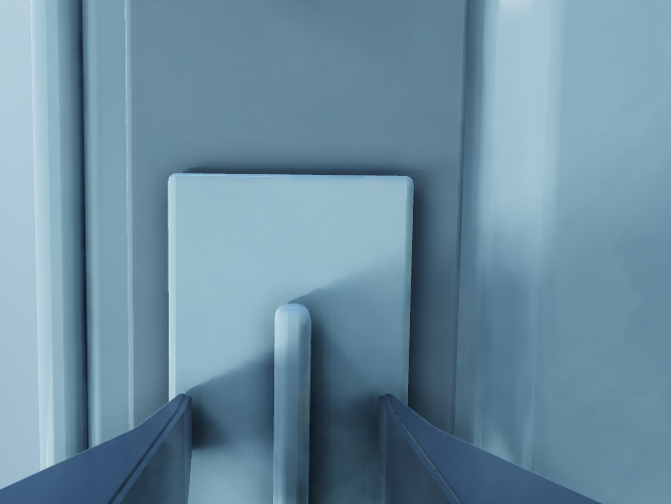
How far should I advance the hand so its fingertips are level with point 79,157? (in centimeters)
Still 0.7 cm.

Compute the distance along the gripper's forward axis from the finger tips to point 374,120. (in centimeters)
I'd say 0.5 cm.

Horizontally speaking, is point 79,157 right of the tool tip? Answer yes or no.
no

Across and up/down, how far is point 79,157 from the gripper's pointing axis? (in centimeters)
You'd move 4.2 cm left and 5.5 cm up.

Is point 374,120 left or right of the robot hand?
From what I can see, right.

